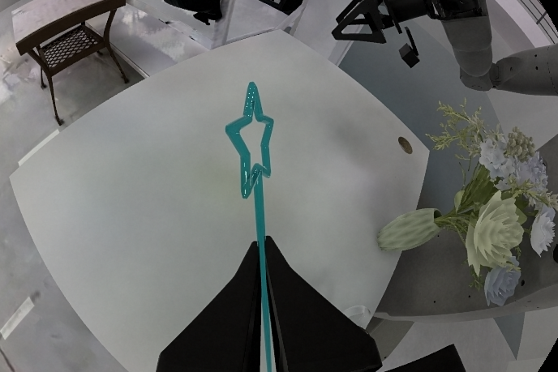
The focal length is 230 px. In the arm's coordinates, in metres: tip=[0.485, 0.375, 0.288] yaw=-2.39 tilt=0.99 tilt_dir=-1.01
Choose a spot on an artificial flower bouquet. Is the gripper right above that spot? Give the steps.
Artificial flower bouquet: pixel (504, 174)
Spot straight below the gripper: (221, 274)
Error right in the picture ≈ 0.165 m
Error up in the picture ≈ 0.023 m
Picture right, in the arm's axes = (cos(yaw), sin(yaw)) = (cos(-2.39), sin(-2.39)) = (-0.731, -0.683)
Picture up, in the arm's axes = (-sin(yaw), cos(yaw)) = (0.683, -0.731)
Move = error right × picture right + error up × picture up = 0.165 × (-0.731, -0.683) + 0.023 × (0.683, -0.731) = (-0.105, -0.130) m
Target = tip + move = (0.485, 0.375) + (-0.105, -0.130) = (0.380, 0.245) m
Distance to move = √((-0.105)² + (-0.130)²) = 0.167 m
Lined up (within 0.02 m)? 0.167 ≥ 0.02, so no
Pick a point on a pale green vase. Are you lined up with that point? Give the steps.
Pale green vase: pixel (396, 234)
Spot straight below the gripper: (221, 274)
Error right in the picture ≈ 0.259 m
Error up in the picture ≈ 0.037 m
Picture right, in the arm's axes = (cos(yaw), sin(yaw)) = (cos(-2.39), sin(-2.39)) = (-0.731, -0.683)
Picture up, in the arm's axes = (-sin(yaw), cos(yaw)) = (0.683, -0.731)
Move = error right × picture right + error up × picture up = 0.259 × (-0.731, -0.683) + 0.037 × (0.683, -0.731) = (-0.164, -0.204) m
Target = tip + move = (0.485, 0.375) + (-0.164, -0.204) = (0.321, 0.171) m
Distance to move = √((-0.164)² + (-0.204)²) = 0.262 m
Lined up (within 0.02 m)? 0.262 ≥ 0.02, so no
